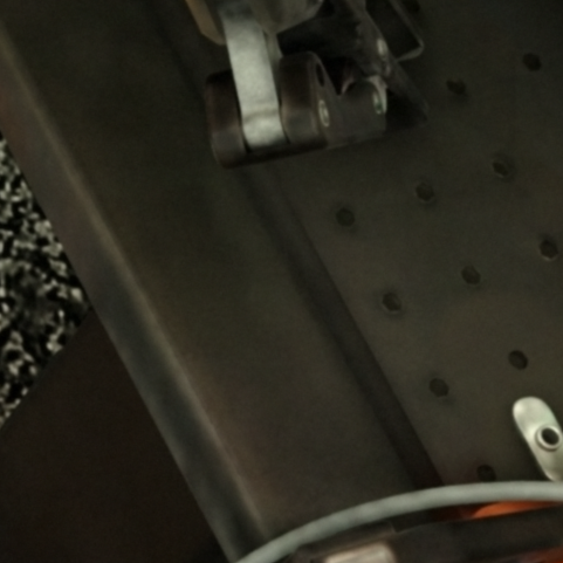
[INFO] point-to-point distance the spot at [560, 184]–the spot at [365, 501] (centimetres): 11
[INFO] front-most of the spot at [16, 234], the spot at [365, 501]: spot at [365, 501]
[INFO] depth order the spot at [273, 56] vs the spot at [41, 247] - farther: spot at [41, 247]
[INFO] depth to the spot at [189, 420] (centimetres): 121
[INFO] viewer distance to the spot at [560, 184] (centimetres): 126
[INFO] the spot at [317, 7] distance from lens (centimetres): 116
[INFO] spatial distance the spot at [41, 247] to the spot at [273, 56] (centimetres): 108
